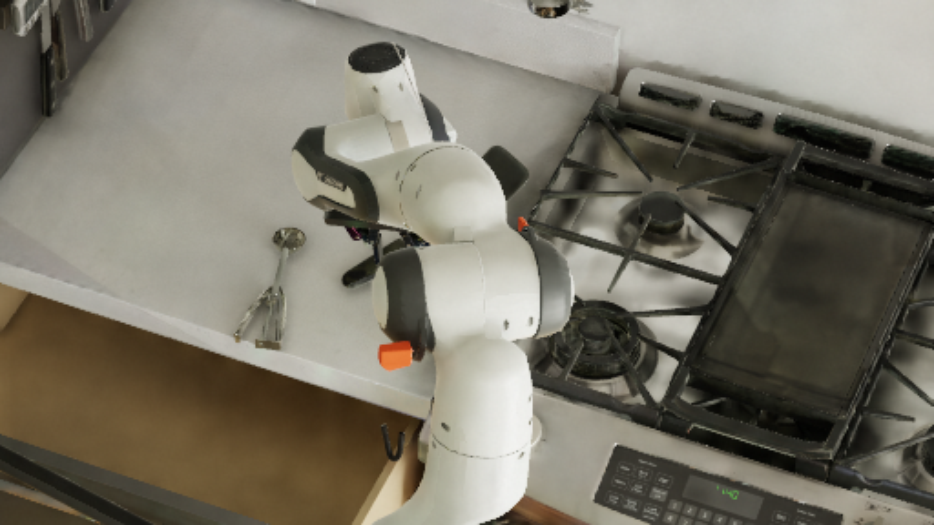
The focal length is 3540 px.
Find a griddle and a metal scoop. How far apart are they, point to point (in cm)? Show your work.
Griddle: pixel (778, 352), depth ≈ 439.0 cm
Metal scoop: pixel (289, 245), depth ≈ 457.7 cm
Offset in the image plane ≈ 63.0 cm
Depth offset = 457.7 − 439.0 = 18.7 cm
Total distance = √(offset in the image plane² + depth offset²) = √(63.0² + 18.7²) = 65.7 cm
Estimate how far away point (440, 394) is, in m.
3.79
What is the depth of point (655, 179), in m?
4.74
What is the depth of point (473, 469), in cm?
379.4
